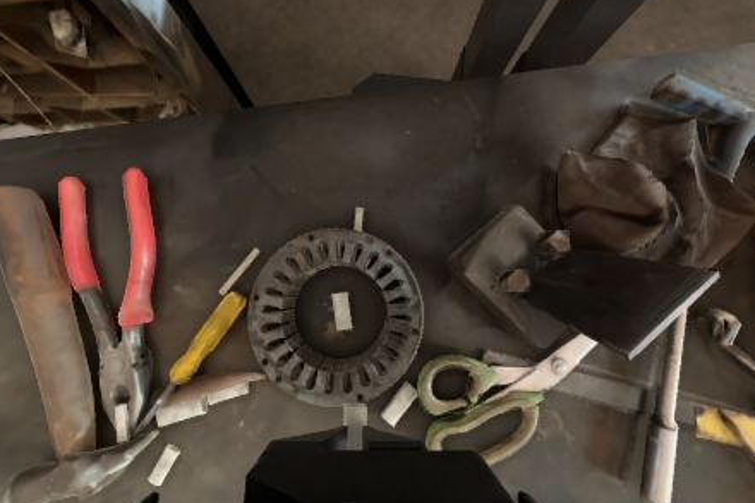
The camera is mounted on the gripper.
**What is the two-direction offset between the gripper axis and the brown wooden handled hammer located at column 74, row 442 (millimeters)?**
Left by 208 millimeters, down by 24 millimeters.

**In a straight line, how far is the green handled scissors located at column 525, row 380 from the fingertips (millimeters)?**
Approximately 143 millimeters.

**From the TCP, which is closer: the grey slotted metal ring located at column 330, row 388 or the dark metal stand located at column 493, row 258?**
The grey slotted metal ring.

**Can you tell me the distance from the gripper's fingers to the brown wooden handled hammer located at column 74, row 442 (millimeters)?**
Approximately 213 millimeters.

